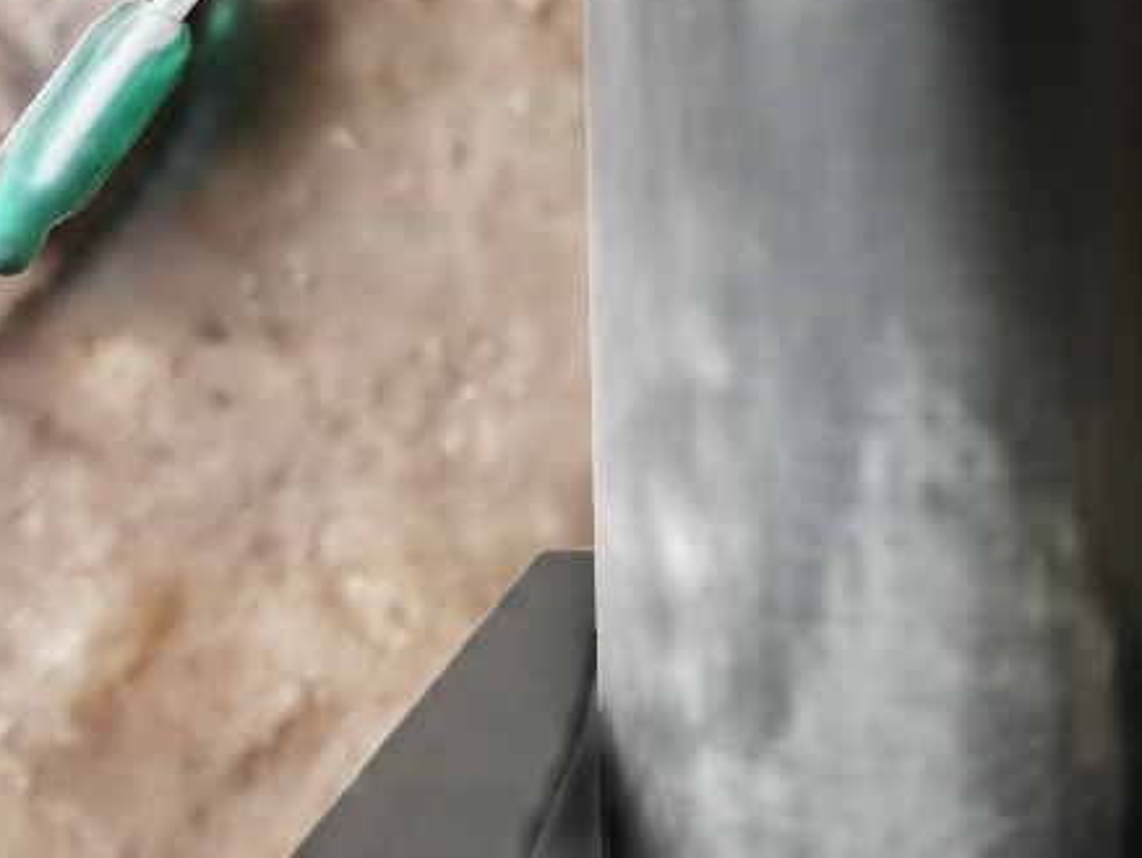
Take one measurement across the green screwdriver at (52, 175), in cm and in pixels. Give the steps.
Physical size ~ 1.9 cm
Endpoints: (5, 140), (88, 202)
Size in pixels = sqrt((88 - 5)**2 + (202 - 140)**2) = 104 px
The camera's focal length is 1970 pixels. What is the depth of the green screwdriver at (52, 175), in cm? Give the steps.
Depth = focal length * physical size / size in pixels = 1970 * 1.9 / 104 = 36.0 cm
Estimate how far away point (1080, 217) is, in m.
0.08
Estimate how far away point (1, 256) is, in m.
0.38
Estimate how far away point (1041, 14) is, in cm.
7.4
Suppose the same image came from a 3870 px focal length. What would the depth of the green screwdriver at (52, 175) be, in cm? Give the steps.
Depth = focal length * physical size / size in pixels = 3870 * 1.9 / 104 = 70.7 cm
